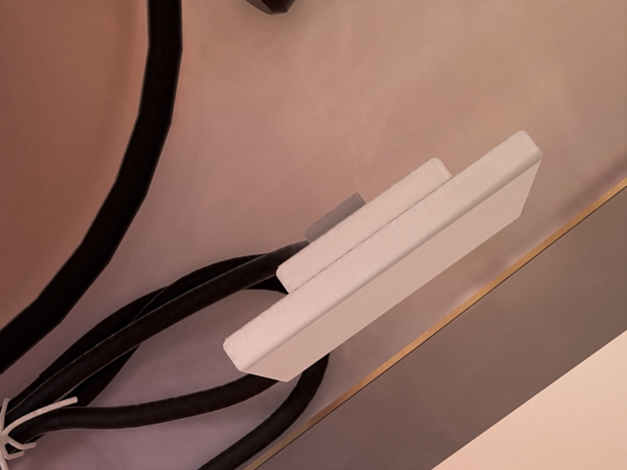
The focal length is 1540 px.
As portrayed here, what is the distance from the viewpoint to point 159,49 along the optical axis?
699 mm

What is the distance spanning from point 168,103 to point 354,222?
0.374 m

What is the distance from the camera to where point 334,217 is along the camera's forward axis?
0.356 metres

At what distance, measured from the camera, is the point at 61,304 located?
0.691m

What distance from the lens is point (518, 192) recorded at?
36.4cm

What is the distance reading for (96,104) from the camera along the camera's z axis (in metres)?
0.649

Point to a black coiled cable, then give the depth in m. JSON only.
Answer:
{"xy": [132, 418], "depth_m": 0.680}

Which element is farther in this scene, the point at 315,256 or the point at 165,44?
the point at 165,44

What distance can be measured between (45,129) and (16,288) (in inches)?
4.38

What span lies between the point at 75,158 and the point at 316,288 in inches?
13.05

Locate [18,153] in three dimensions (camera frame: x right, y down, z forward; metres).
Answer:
(-0.110, -0.030, 0.577)

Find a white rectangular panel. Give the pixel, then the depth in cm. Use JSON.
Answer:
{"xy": [339, 287], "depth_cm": 33.3}

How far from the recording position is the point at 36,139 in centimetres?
58.8

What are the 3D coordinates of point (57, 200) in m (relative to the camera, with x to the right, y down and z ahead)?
(-0.108, -0.015, 0.650)

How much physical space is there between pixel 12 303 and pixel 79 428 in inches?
2.50

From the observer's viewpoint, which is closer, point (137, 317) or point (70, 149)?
point (70, 149)

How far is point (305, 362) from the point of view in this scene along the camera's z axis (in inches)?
16.10

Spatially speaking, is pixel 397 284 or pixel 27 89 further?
pixel 27 89

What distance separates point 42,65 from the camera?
565mm
